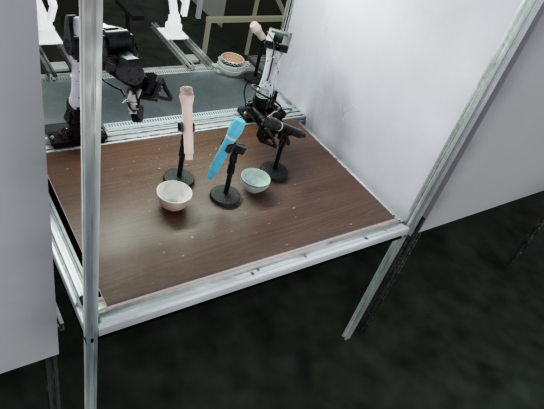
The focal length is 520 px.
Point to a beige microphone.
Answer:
(185, 103)

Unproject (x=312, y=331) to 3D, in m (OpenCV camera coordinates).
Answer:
(0.191, 0.597, 2.418)

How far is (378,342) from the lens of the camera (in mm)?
2459

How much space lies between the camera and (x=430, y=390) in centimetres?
232.0

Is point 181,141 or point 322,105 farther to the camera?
point 322,105

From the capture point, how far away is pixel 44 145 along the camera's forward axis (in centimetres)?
90.0

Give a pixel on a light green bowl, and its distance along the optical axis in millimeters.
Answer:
(255, 175), 1899 millimeters

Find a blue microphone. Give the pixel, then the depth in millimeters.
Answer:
[237,124], 1606 millimeters

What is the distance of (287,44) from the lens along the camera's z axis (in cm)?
193.5

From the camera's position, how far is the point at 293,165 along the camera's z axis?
2.06 metres

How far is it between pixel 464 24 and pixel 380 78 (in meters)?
0.39

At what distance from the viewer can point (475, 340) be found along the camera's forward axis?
2.61m

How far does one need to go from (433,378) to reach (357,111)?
1267mm

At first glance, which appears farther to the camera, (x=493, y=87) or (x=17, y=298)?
(x=493, y=87)

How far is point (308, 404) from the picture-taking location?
213.0 centimetres

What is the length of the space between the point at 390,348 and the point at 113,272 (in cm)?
150.4

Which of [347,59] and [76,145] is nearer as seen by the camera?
[76,145]

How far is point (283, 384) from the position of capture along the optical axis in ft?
7.13

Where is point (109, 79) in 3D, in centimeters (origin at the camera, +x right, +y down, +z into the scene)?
(-70.6, -54.2, 224.0)

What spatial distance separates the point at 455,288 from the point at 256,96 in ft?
5.51

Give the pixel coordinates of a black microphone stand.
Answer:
[280, 173]
